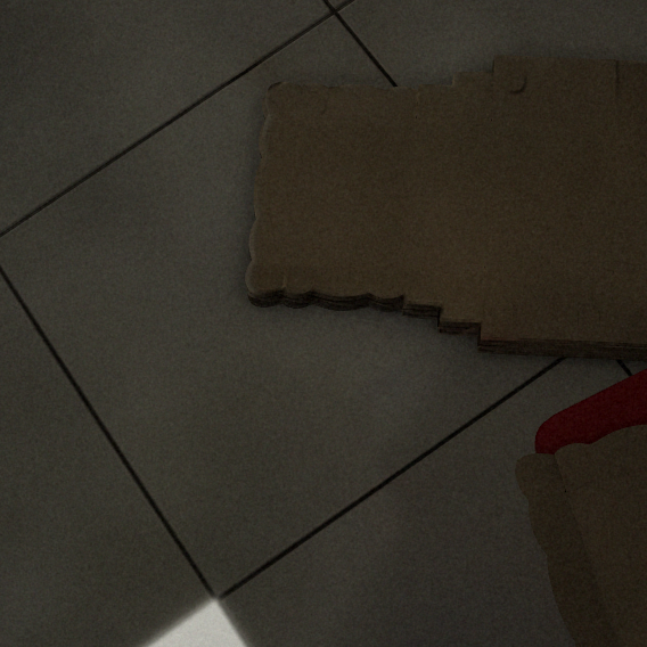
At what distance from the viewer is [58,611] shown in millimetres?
1245

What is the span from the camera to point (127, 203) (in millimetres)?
1354

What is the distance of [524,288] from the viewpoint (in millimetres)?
1253

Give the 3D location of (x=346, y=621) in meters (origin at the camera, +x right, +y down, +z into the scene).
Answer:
(0.019, 0.249, 1.219)

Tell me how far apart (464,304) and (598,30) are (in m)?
0.311

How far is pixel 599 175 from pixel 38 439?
549 mm

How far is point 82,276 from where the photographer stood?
1.336m

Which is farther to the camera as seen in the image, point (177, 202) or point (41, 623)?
point (177, 202)

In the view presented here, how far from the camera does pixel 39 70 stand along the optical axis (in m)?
1.407

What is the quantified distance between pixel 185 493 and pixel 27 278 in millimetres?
256

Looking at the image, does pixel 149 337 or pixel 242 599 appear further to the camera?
pixel 149 337

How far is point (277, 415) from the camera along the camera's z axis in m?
1.279

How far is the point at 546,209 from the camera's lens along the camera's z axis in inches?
50.14

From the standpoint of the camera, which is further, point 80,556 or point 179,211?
point 179,211

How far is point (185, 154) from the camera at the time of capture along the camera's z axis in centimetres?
136.4

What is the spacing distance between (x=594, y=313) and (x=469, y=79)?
247 mm

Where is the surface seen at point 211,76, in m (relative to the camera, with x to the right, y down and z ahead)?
(-0.108, -0.236, 1.386)

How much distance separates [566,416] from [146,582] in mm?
418

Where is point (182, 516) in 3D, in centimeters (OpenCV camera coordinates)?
(-12.2, 16.8, 125.9)

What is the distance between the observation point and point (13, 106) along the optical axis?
139.7 centimetres

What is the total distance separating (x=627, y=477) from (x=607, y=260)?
29.2cm
